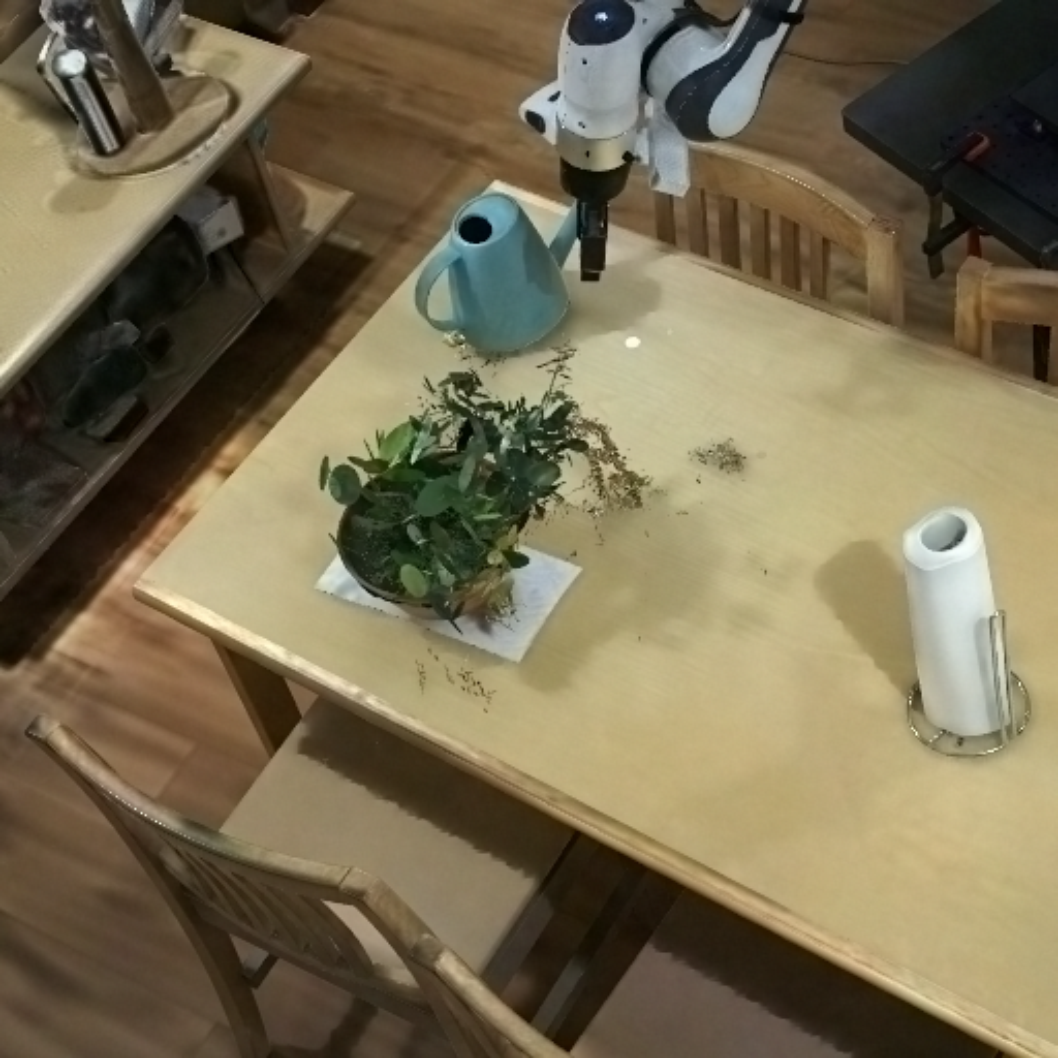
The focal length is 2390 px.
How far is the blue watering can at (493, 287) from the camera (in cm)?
296.1
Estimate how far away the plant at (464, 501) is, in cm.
267.1
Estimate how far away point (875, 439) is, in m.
2.764
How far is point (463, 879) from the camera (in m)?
2.836
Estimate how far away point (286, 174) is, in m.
4.190
